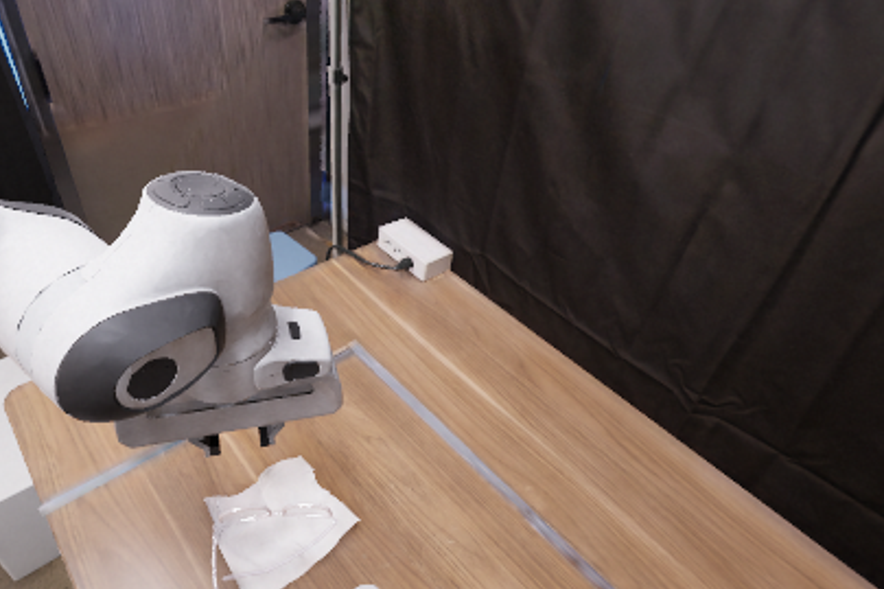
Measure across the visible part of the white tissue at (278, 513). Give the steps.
Physical size: about 12.4 cm
Endpoints: (259, 477), (307, 569)
Size in pixels = sqrt((307 - 259)^2 + (569 - 477)^2) = 104 px
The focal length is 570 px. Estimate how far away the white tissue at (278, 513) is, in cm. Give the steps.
Depth = focal length * physical size / size in pixels = 570 * 12.4 / 104 = 68.0 cm
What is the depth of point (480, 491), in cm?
73.9
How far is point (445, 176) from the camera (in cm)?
99.6
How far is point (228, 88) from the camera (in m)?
2.07
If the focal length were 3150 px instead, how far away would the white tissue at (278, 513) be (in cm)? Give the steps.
Depth = focal length * physical size / size in pixels = 3150 * 12.4 / 104 = 375.6 cm
